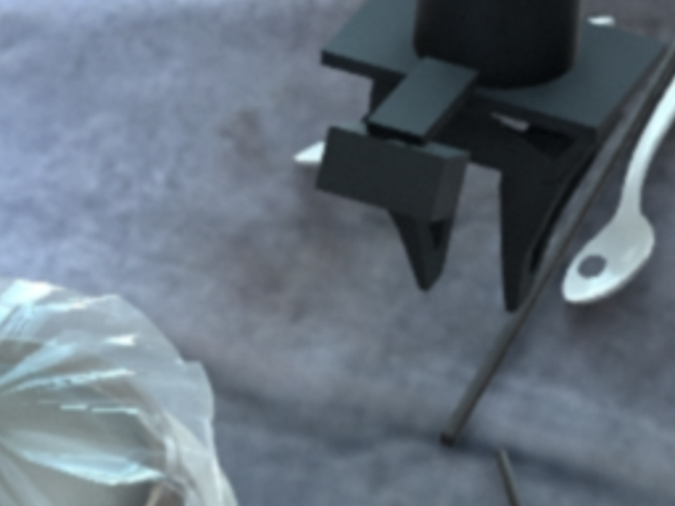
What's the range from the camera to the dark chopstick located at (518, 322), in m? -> ~1.87 m.
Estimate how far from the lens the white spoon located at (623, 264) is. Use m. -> ~1.89 m.
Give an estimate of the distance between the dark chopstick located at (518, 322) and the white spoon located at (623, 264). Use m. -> ~0.05 m.
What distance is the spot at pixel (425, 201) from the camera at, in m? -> ~1.70 m.
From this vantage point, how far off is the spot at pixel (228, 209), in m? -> ~1.93 m.
